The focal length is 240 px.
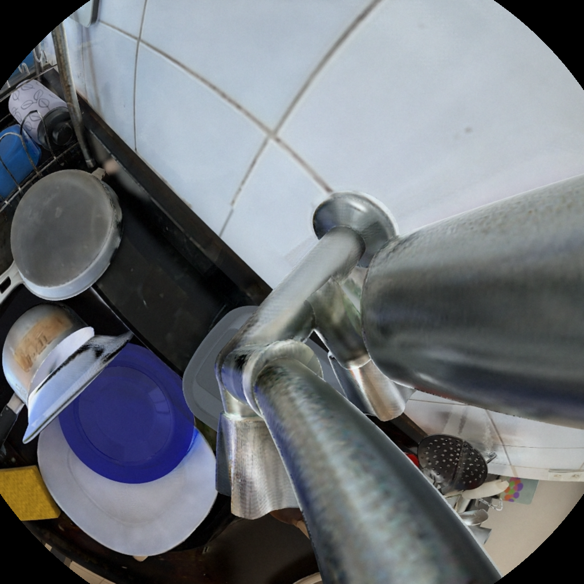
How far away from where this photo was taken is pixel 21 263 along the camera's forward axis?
0.498ft

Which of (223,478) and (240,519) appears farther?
(240,519)

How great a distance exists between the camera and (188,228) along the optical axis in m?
0.237

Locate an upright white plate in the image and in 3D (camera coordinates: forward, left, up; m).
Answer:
[80, 366], at (0.184, 0.227, -0.080)

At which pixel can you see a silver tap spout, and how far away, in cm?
[393,501], 1.8 cm

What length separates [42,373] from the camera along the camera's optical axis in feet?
0.823

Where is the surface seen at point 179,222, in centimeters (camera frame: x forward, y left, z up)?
(23.4, 11.9, 7.4)

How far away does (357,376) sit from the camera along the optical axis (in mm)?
113

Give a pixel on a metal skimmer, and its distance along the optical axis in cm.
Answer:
(450, 483), 19.3 cm

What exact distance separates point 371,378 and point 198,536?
1.271ft

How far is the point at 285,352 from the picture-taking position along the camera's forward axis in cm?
6.9

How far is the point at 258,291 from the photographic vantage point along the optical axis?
10.21 inches

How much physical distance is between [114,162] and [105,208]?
0.059 metres

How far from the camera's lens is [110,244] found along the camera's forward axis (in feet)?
0.774

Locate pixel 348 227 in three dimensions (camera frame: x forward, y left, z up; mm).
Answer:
(122, -29, 34)

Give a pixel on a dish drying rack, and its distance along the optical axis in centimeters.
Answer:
[76,120], 16.3 centimeters

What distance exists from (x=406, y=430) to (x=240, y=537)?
1.039 ft

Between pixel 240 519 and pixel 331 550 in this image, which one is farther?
pixel 240 519

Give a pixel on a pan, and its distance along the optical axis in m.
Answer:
(59, 254), 0.174 m

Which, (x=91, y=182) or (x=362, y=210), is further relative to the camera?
(x=91, y=182)

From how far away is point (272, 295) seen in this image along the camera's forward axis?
10.6 centimetres
